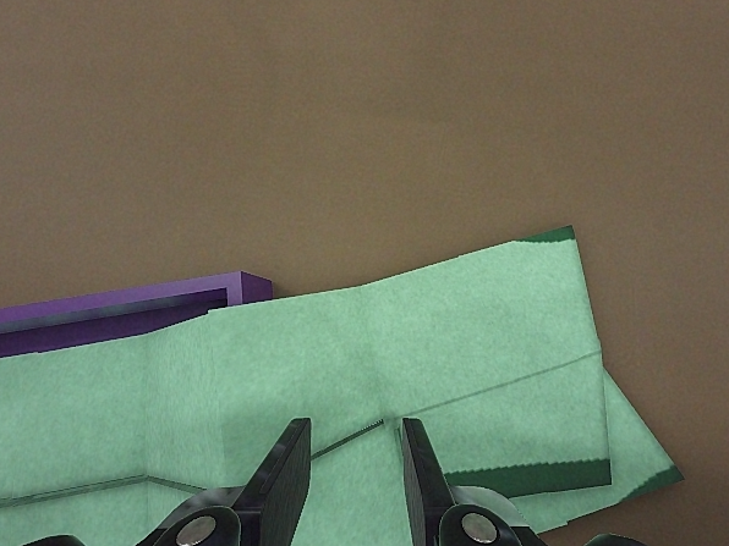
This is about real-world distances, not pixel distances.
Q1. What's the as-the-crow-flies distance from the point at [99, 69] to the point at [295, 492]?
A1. approximately 13.4in

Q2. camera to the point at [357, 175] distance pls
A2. approximately 7.1in

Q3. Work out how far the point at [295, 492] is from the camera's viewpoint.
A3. approximately 2.5in

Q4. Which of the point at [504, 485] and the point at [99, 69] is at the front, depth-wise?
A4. the point at [504, 485]

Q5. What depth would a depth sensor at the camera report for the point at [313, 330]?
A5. approximately 5.3in

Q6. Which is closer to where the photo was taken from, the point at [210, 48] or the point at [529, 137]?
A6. the point at [529, 137]

